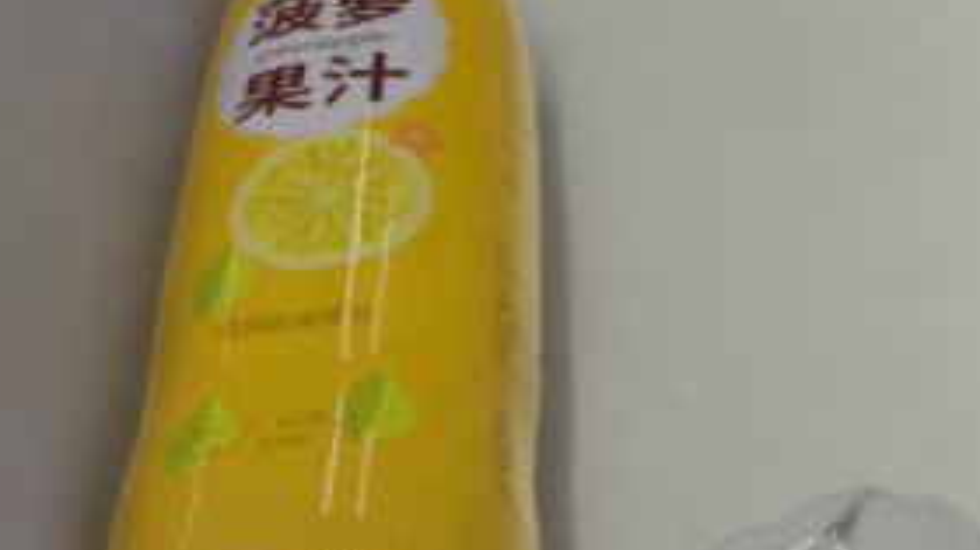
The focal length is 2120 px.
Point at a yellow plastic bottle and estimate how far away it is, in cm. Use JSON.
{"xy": [323, 243], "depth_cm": 35.2}
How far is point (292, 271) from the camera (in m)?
0.349
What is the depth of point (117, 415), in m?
0.343
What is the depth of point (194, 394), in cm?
33.6
